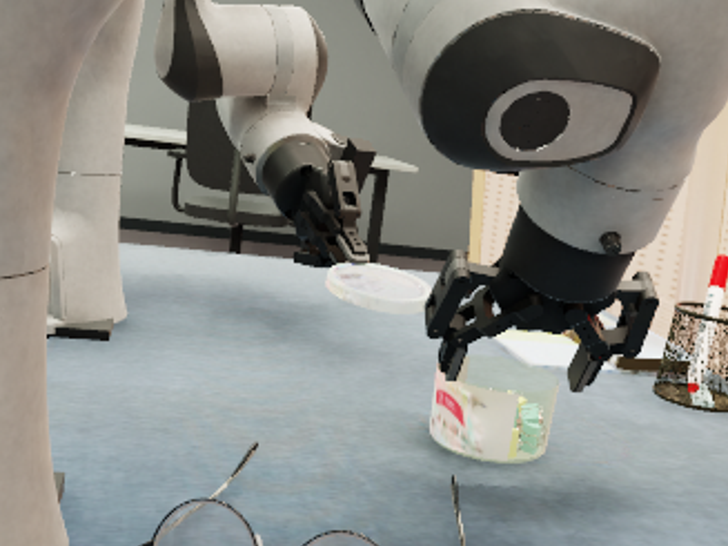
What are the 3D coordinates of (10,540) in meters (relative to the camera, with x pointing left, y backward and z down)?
(0.151, -0.397, 0.114)

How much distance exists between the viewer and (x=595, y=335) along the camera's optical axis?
23.48 inches

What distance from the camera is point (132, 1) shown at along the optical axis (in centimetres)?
79.6

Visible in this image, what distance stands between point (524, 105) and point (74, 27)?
19.1 centimetres

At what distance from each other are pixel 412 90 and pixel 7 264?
19.1 cm

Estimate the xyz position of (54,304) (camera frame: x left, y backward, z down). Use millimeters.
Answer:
(277, -839, 28)

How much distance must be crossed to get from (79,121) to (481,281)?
438 millimetres

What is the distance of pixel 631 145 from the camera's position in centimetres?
46.0

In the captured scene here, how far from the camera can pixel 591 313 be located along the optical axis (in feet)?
1.936

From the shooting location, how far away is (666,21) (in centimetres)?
41.1

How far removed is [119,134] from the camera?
0.873 metres

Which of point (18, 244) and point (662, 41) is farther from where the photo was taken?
point (662, 41)

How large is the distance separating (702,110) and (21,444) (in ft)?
1.155

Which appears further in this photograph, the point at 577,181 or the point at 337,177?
the point at 337,177

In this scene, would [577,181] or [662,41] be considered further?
[577,181]

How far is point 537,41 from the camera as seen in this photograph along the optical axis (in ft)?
1.290

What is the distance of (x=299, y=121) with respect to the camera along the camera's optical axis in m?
1.008

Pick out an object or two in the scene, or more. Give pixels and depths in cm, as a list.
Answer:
- black mesh pen holder (677,393): 86.9 cm
